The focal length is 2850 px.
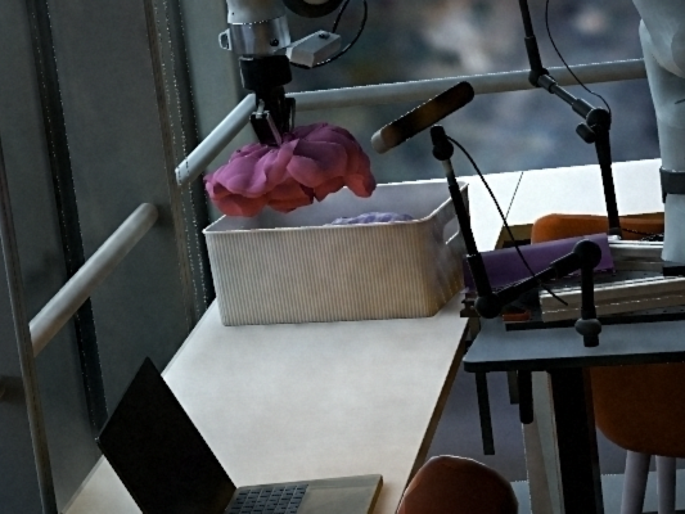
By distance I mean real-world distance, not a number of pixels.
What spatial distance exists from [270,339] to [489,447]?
0.385 metres

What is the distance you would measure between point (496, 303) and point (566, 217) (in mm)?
1021

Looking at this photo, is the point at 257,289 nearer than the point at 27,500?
No

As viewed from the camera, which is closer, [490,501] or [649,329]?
[490,501]

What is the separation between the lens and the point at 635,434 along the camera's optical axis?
5.052 m

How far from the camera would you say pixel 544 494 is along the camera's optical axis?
5.260 m

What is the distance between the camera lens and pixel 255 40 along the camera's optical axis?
419.1cm

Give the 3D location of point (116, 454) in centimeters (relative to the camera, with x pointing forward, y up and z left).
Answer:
(336.6, -23.3, 26.7)

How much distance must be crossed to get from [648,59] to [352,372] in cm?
65.6

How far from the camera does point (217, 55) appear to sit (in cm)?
568.9

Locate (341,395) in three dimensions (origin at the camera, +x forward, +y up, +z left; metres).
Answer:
(4.094, -0.199, 0.002)

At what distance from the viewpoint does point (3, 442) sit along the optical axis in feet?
12.354

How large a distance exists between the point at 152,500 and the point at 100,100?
4.630 ft

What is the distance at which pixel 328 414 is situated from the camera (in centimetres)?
400.5

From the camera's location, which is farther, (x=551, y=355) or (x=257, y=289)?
(x=257, y=289)

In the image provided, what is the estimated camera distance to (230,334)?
4519mm

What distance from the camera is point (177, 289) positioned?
4738 millimetres

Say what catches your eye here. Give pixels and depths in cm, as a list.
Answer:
- pink cloth (249, 183): 421.5 cm
